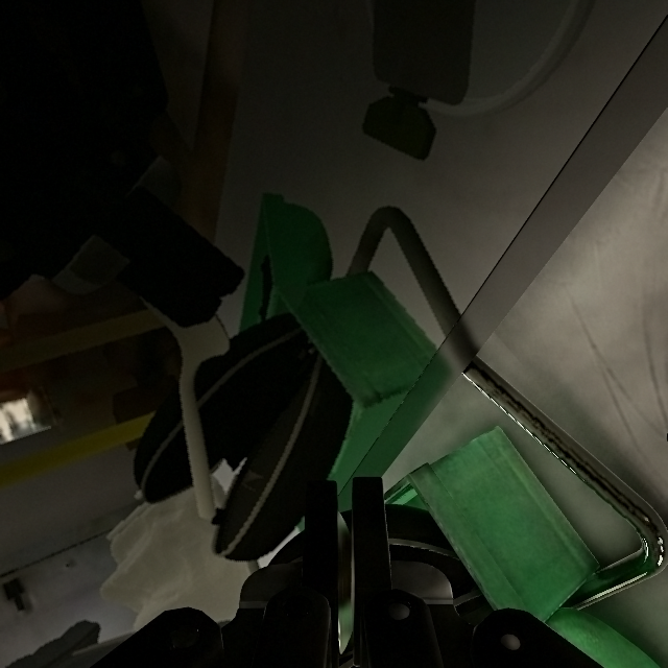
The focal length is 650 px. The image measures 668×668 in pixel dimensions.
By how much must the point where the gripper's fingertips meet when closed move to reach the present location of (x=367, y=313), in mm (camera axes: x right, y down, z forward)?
(6, -49, 4)

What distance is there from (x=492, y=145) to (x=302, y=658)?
10.2cm

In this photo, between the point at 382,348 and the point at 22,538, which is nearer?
the point at 22,538

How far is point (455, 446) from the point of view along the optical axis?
1.119ft

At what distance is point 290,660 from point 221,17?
3.70 inches

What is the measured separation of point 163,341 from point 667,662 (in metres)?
0.269

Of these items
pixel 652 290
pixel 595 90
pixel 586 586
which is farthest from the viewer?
pixel 586 586

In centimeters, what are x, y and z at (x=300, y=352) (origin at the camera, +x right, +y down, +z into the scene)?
(-0.8, 0.4, 16.0)

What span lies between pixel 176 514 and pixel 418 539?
11.3 cm

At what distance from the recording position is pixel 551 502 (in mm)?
294

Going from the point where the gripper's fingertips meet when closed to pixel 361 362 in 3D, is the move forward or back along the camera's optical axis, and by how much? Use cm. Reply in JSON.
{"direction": "forward", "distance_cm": 2.9}

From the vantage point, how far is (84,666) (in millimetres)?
305

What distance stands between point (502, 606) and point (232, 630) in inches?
6.77

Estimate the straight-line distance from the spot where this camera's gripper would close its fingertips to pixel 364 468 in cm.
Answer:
14.2

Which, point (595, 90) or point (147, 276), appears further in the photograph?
point (595, 90)

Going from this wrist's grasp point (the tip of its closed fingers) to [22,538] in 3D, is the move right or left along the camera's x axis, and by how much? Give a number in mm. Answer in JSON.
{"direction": "left", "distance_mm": 77}

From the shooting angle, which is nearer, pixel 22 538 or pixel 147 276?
pixel 147 276

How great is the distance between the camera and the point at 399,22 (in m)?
0.091

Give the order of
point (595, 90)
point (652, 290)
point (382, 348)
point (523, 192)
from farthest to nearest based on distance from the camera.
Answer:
point (652, 290), point (382, 348), point (523, 192), point (595, 90)

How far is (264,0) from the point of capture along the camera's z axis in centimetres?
7.6

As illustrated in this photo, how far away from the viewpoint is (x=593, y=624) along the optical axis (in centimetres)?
27.3

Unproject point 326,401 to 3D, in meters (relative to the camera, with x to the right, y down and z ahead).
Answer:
(-0.002, 0.021, 0.199)

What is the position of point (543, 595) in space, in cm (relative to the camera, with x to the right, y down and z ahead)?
(8.6, 10.7, 26.8)

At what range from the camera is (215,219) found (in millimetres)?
103

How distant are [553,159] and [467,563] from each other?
0.172 metres

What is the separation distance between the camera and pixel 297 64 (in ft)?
0.285

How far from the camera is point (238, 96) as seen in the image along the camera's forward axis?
0.086 m
